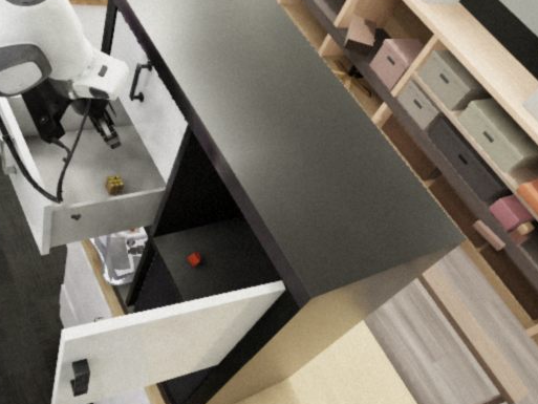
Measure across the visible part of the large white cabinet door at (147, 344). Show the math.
True size ≈ 33.8 cm
Endpoints: (55, 372), (269, 308)
Size in pixels = √((269 - 55)² + (372 - 308)²) = 223 px
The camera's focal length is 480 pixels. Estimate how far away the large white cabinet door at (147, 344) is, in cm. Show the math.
Distance = focal length · true size / size in pixels = 480 · 33.8 / 223 = 72.8 cm
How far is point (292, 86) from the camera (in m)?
0.956
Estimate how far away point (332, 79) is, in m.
1.025
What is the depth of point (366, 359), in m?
1.626
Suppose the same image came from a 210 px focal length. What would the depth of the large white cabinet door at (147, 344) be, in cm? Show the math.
Distance = focal length · true size / size in pixels = 210 · 33.8 / 223 = 31.8 cm
